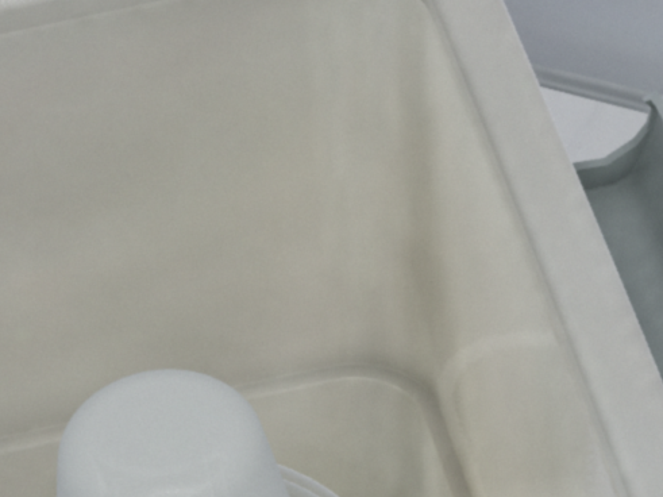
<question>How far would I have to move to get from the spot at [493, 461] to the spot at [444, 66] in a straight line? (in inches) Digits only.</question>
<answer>2.9</answer>
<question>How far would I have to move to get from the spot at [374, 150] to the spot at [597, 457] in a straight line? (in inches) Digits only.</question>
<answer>5.0</answer>
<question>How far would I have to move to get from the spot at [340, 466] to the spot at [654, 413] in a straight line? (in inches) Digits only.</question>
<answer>6.9</answer>
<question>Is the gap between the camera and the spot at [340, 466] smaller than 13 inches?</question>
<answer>Nope</answer>
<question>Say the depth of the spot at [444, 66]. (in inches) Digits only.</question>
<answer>27.3</answer>
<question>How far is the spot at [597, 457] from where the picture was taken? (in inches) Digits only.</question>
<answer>24.6</answer>
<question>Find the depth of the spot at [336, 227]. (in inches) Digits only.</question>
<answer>29.5</answer>
